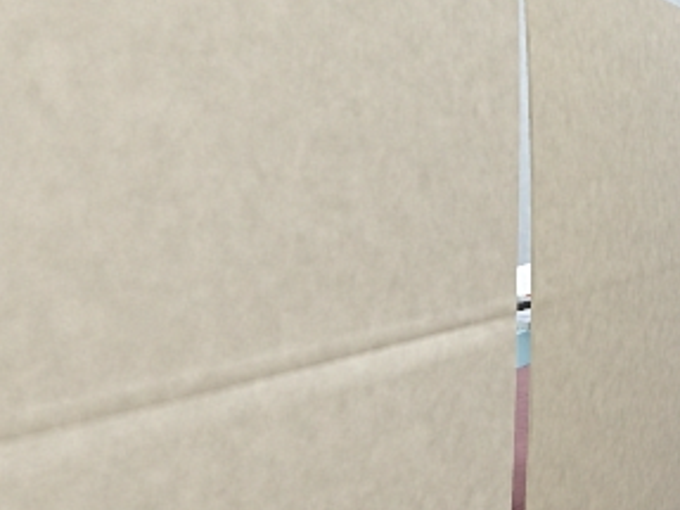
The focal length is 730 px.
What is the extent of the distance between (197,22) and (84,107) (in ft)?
0.423

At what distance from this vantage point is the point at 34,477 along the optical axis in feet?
1.741

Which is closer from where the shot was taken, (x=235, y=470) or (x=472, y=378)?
(x=235, y=470)

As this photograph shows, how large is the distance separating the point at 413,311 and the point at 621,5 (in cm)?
67.9

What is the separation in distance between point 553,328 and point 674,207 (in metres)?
0.476

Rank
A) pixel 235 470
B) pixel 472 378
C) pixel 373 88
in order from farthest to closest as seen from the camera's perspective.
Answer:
pixel 472 378 > pixel 373 88 > pixel 235 470

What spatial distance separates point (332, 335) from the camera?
0.744 meters

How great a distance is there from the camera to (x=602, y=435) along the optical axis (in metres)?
1.143

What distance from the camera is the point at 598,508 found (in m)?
1.160

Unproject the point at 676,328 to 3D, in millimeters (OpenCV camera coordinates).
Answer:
(661, 139, 1333)

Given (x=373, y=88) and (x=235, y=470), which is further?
(x=373, y=88)

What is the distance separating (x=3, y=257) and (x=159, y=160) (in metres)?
0.153

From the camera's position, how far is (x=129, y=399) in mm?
589

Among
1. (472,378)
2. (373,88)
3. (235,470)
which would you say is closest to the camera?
(235,470)

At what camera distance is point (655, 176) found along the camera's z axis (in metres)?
1.219

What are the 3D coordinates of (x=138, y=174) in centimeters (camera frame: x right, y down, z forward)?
(-16.4, -6.6, 58.1)

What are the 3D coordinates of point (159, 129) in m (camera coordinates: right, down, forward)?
(-0.149, -0.104, 0.590)

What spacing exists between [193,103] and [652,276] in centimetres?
94.2

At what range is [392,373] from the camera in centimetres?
80.2

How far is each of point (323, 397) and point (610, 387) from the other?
2.049ft

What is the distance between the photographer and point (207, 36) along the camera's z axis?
61.0 cm

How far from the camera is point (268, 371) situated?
69.0 cm
